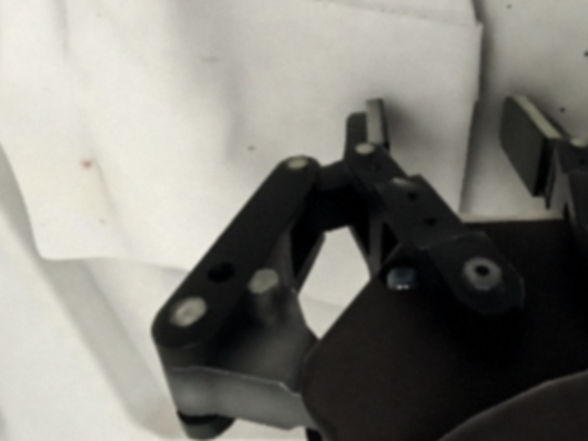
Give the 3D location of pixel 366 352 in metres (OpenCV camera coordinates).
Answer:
(0.014, 0.019, 0.076)

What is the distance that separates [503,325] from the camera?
2.70 inches

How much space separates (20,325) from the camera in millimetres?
369

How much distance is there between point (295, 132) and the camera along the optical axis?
0.594 ft

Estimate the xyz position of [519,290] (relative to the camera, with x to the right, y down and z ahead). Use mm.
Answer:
(37, 10, 69)

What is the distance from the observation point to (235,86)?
0.541 feet

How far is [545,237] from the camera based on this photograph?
88mm

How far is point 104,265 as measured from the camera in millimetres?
295

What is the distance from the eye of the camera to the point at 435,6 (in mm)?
126

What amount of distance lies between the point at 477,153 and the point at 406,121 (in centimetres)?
4.0

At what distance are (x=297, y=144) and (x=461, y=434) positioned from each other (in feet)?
0.490

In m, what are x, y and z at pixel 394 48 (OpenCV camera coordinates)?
(0.036, -0.060, 0.138)

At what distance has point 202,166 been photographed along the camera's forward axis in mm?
191

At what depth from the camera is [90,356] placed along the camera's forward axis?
30.6 centimetres
